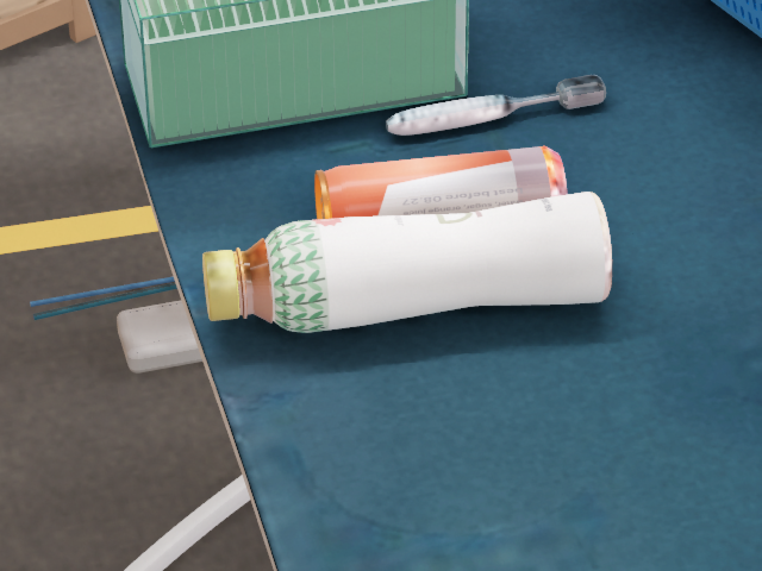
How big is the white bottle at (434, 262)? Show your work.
True size: about 20.8 cm
Opposite edges: (238, 283), (610, 245)
Apparent size = sqrt((610 - 238)^2 + (283 - 245)^2) = 374 px
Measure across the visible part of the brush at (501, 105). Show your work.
True size: about 14.1 cm
Opposite edges: (385, 126), (605, 87)
Apparent size = sqrt((605 - 385)^2 + (126 - 87)^2) = 223 px
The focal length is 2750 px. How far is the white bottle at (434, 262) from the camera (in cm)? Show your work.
Depth = focal length * true size / apparent size = 2750 * 20.8 / 374 = 152.9 cm
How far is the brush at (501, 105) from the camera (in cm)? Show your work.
Depth = focal length * true size / apparent size = 2750 * 14.1 / 223 = 173.9 cm
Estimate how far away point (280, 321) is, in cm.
153.2
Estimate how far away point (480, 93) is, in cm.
173.3
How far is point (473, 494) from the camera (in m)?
1.457
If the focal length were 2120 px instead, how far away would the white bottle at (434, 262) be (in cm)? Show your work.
Depth = focal length * true size / apparent size = 2120 * 20.8 / 374 = 117.9 cm
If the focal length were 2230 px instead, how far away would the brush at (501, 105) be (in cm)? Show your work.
Depth = focal length * true size / apparent size = 2230 * 14.1 / 223 = 141.0 cm
